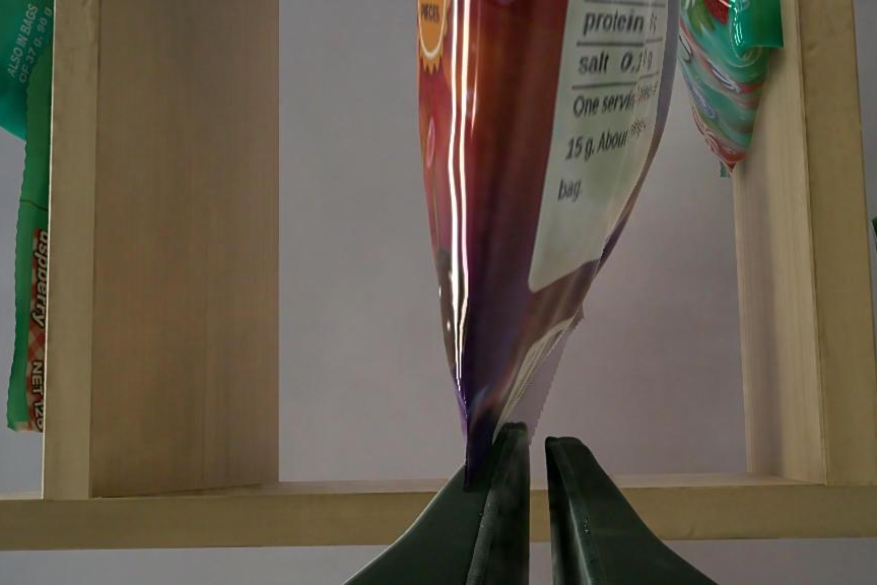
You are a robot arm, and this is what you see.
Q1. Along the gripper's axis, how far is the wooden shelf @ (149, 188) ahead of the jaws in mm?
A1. Around 199 millimeters to go.

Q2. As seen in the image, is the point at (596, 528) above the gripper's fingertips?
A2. No.

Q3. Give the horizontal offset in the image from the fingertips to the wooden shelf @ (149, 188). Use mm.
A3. About 115 millimeters left.

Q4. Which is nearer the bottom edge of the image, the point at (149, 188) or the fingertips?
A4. The fingertips are nearer the bottom of the image than the point at (149, 188).

